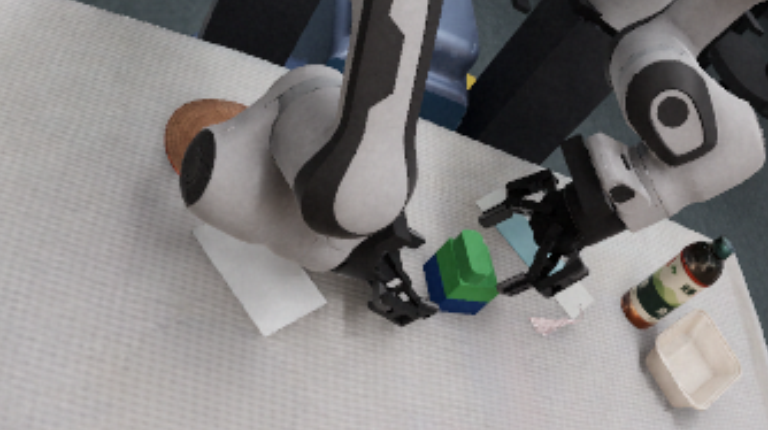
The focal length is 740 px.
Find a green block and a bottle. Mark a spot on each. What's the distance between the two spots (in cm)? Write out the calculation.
Green block: at (474, 263), depth ≈ 82.8 cm
Bottle: at (677, 272), depth ≈ 98.1 cm
Gap in the image plane ≈ 29.4 cm
Depth gap = 98.1 - 82.8 = 15.3 cm
Distance = √(gap in the image plane² + depth gap²) = √(29.4² + 15.3²) = 33.1 cm
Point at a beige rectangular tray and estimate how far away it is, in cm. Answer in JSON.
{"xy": [681, 375], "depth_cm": 105.6}
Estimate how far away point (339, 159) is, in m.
0.55
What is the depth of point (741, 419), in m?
1.08
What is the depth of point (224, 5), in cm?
103.6
